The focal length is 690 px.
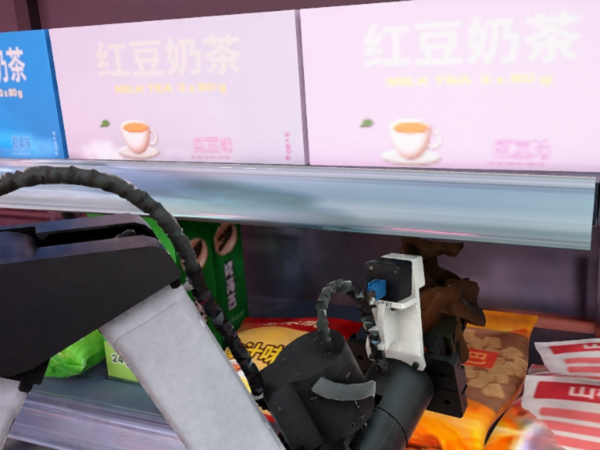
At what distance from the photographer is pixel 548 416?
60.4cm

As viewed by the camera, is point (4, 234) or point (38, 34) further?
point (38, 34)

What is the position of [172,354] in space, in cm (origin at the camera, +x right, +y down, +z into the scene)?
(-7.8, 7.9, 42.7)

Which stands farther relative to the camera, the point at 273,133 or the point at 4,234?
the point at 273,133

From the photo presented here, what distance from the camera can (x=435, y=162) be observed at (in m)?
0.570

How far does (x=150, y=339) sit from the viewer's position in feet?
1.368

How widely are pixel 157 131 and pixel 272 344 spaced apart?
0.265m

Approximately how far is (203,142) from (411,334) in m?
0.276

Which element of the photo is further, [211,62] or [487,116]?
[211,62]

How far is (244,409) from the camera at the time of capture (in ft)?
1.496

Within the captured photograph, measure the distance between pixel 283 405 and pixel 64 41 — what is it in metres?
0.456

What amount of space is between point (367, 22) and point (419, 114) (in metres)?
0.087

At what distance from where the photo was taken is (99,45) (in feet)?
2.284

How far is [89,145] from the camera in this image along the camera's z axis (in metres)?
0.737

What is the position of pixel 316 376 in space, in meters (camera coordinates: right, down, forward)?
(0.011, 0.103, 0.466)

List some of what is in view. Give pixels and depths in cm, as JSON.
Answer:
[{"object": "pink box", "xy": [251, 83], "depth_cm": 62.9}]

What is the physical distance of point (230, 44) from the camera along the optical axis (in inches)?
24.75

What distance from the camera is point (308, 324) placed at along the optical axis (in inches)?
31.66
